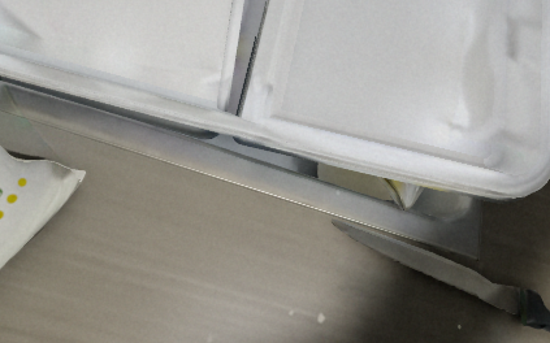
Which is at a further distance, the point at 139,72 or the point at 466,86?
the point at 466,86

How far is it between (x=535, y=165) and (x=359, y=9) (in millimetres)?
184

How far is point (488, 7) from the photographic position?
1.427 feet

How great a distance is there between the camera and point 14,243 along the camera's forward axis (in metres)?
0.270

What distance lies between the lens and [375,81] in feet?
1.298

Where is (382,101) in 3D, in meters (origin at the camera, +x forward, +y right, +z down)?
(0.395, 0.087, -0.059)

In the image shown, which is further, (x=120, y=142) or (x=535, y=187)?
(x=535, y=187)

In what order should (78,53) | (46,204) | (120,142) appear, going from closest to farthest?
(46,204)
(78,53)
(120,142)

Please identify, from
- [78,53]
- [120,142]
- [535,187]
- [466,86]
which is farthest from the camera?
[466,86]

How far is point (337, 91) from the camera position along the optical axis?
385 millimetres

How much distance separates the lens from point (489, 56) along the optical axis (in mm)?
428

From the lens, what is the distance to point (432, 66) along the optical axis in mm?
412

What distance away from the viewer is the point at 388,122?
393mm

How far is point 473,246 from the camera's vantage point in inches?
16.48

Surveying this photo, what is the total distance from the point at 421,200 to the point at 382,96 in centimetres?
14.2

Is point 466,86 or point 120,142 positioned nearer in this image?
point 120,142

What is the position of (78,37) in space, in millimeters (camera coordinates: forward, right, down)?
(318, -142, -97)

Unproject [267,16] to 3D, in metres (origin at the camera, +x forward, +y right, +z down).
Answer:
(0.345, -0.006, -0.117)

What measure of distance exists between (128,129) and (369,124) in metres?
0.192

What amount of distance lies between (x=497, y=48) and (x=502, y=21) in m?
0.028

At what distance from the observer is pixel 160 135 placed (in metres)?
0.347

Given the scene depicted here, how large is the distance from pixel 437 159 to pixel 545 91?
115 millimetres

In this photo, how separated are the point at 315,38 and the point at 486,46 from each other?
0.158 metres
